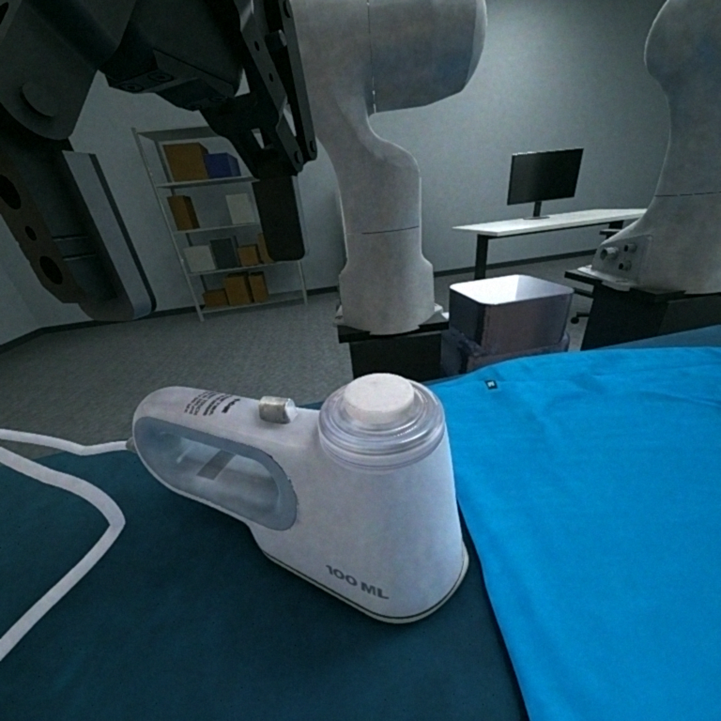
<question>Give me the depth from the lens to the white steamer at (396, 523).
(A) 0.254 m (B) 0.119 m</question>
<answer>B</answer>
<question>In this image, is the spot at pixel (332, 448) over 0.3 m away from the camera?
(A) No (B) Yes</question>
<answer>A</answer>
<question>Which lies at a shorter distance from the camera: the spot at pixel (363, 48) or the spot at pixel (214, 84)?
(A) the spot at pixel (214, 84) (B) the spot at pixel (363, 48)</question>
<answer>A</answer>
